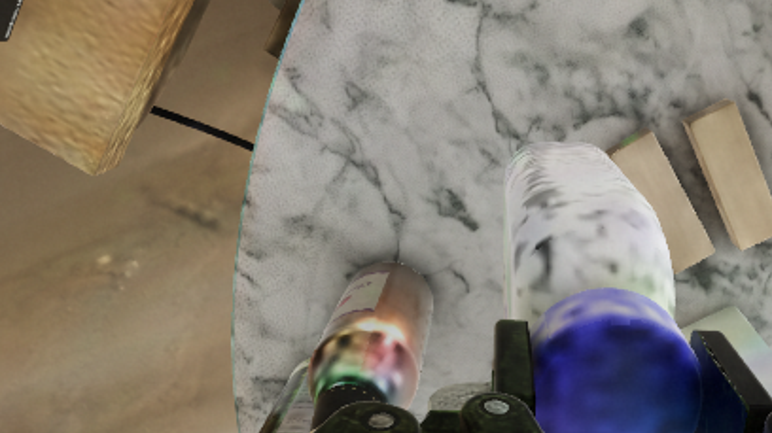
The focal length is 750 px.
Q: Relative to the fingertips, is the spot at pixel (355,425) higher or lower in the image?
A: Lower.
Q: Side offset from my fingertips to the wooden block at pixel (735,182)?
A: Right: 0.102 meters.
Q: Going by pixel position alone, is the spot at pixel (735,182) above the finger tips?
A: Yes.
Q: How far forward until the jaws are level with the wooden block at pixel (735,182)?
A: About 0.223 meters.
